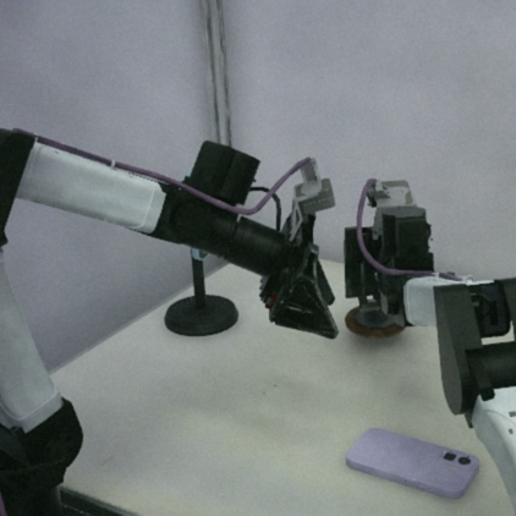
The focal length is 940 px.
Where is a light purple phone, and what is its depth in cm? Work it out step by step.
Position in the image: (398, 461)
Edges: (352, 445), (472, 480)
Size in the image = √((472 − 352)² + (480 − 445)²) = 125 px
True size ≈ 15.5 cm
Depth = focal length × true size / size in the image = 940 × 15.5 / 125 = 116.6 cm
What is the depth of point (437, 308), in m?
0.921
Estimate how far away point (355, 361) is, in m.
1.355
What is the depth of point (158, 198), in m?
0.986
